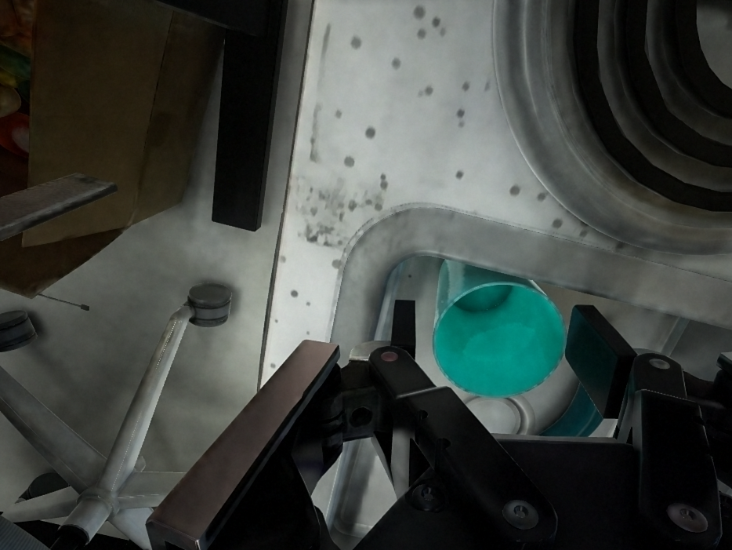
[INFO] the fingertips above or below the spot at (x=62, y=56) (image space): Below
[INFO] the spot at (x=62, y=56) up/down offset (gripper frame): Up 10 cm
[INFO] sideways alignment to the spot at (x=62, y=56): Left 33 cm
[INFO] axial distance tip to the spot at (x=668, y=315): 6 cm
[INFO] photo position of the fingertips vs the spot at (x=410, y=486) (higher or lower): Higher
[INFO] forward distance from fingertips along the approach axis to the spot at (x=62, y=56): 28 cm
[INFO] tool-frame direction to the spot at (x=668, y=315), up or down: Down
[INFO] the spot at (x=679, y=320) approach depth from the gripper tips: 6 cm
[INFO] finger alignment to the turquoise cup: Left 0 cm; down 3 cm
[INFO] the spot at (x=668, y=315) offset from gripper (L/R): Right 10 cm
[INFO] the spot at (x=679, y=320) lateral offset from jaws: Right 11 cm
